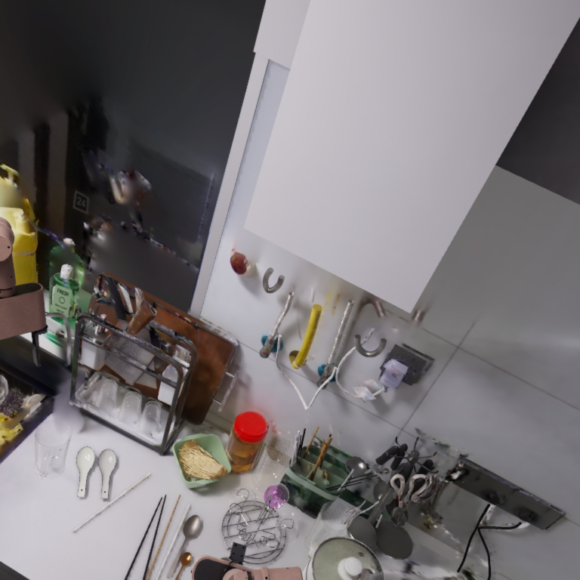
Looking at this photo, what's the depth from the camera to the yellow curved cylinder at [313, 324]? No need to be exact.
approx. 4 feet
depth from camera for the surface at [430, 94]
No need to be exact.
approx. 3 feet
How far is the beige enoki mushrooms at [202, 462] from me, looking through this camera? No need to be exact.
approx. 5 feet
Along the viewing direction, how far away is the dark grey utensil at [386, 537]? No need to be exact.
approx. 5 feet
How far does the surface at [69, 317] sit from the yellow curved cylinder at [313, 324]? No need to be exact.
approx. 3 feet
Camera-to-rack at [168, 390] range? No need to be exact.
approx. 5 feet
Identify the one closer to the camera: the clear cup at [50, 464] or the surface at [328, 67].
the surface at [328, 67]
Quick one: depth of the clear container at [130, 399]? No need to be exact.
approx. 5 feet
